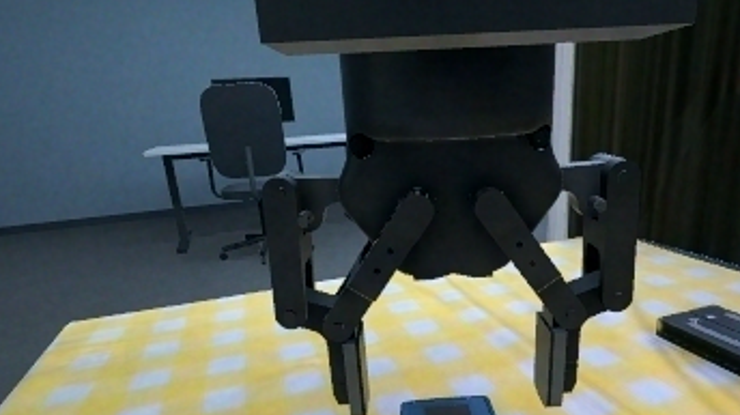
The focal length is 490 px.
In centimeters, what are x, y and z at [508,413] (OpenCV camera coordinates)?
(9.0, 13.3, 28.8)

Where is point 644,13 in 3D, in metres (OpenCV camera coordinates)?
(0.057, -0.039, 0.102)

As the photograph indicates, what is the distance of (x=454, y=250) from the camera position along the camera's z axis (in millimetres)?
182

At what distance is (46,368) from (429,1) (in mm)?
456

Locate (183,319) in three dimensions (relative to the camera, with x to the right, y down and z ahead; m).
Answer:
(-0.182, 0.119, 0.500)

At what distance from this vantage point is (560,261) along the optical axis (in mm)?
576

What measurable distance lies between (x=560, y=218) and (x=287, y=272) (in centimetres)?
97.2

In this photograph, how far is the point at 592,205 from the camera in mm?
176

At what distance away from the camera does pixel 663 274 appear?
50.3cm

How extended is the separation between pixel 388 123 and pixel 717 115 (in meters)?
0.893

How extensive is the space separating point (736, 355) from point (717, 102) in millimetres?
674

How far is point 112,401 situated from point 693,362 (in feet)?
1.386

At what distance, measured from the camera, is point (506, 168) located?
17.6 cm

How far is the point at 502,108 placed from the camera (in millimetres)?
149

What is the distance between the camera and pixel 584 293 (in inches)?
7.31

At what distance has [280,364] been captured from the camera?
385 mm

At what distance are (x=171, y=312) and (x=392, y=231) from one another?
1.376 ft

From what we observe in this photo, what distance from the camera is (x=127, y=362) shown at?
416mm
